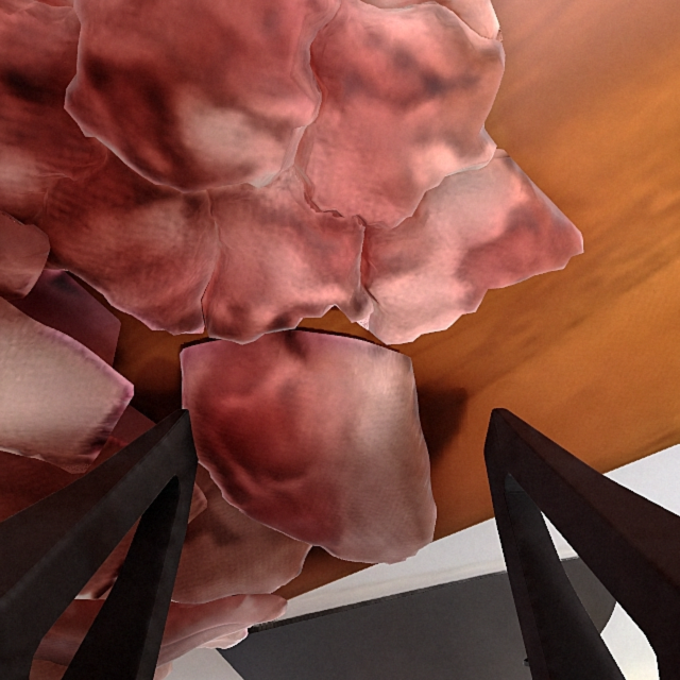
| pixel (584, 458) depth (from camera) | 5.5in |
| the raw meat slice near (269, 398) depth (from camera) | 4.2in |
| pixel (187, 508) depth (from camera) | 4.4in |
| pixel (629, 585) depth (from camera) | 2.5in |
